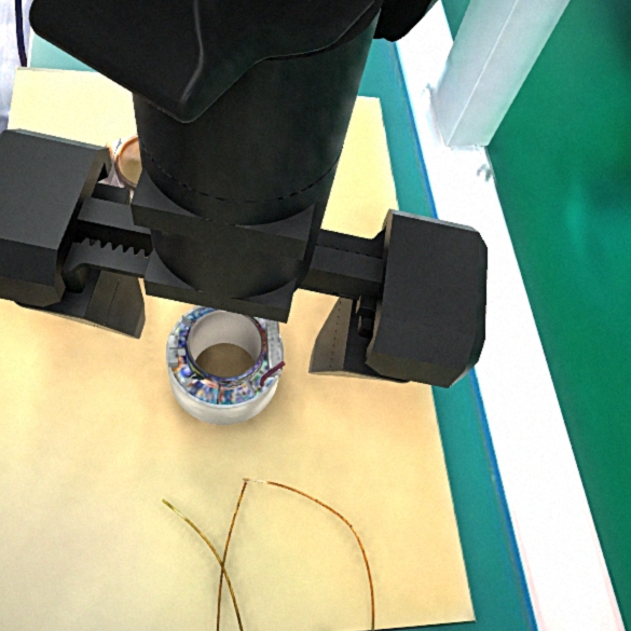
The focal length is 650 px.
Operator: Find which of the grey round housing at 237,391 and the surface at 17,169 lies farther from the camera.
a: the surface at 17,169 b: the grey round housing at 237,391
Robot: b
Operator: Using depth, how far is the grey round housing at 237,391 from the surface at 534,618?
a: 0.177 m b: 0.352 m c: 0.045 m d: 0.089 m
Robot: a
Operator: What depth would a depth sensor at the camera report for the surface at 140,523?
a: 0.445 m b: 0.976 m c: 0.659 m d: 0.300 m
Robot: d
Operator: The surface at 365,258 and the surface at 534,261: which is further from the camera?
a: the surface at 365,258 b: the surface at 534,261
Robot: b
Operator: Say how far the surface at 140,523 is from the surface at 534,261.
a: 0.151 m b: 0.274 m
Robot: b
